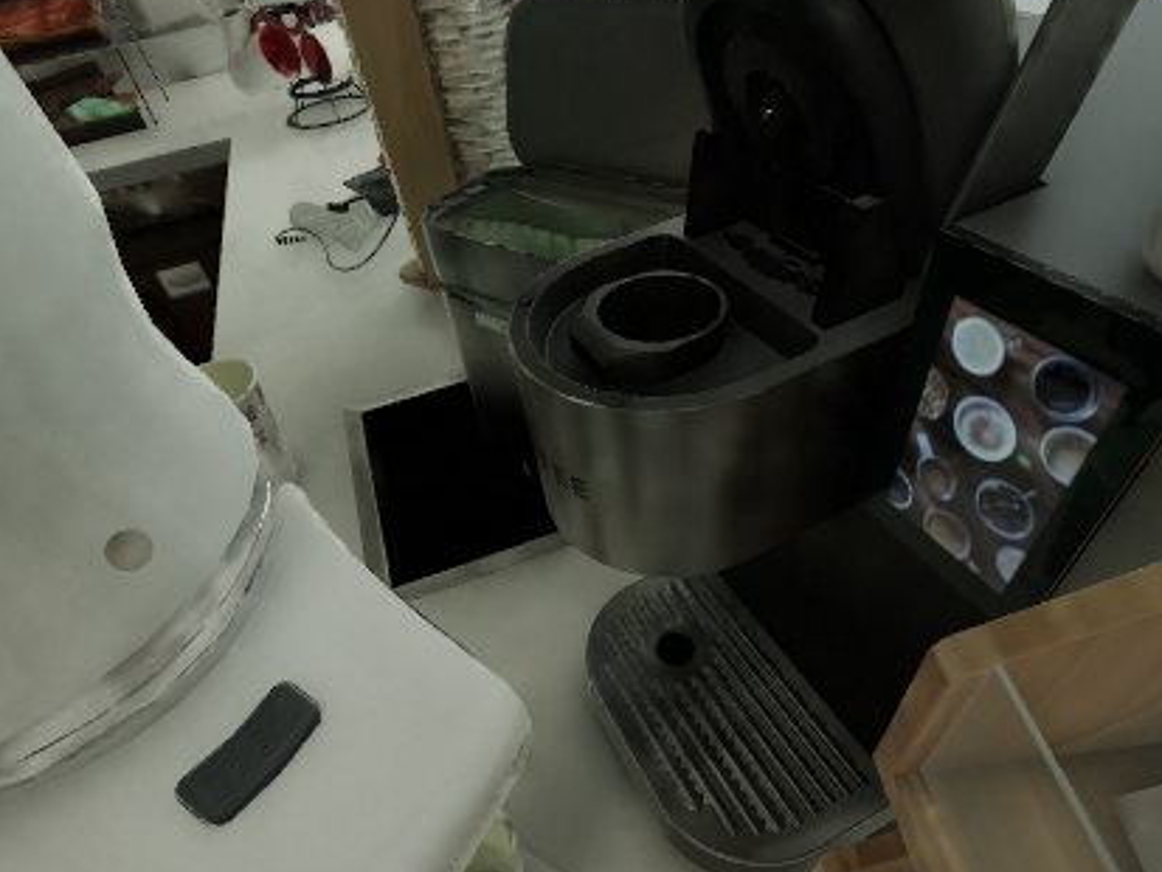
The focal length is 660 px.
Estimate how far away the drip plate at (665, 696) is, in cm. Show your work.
Real size ≈ 19.8 cm
Edge pixels: (610, 597), (821, 851)
Size in pixels = √((821 − 610)² + (851 − 597)²) = 330 px
Depth = focal length × real size ÷ size in pixels = 660 × 19.8 ÷ 330 = 39.6 cm
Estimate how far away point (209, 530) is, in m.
0.101
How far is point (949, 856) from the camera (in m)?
0.135
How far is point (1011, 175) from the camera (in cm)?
20.0
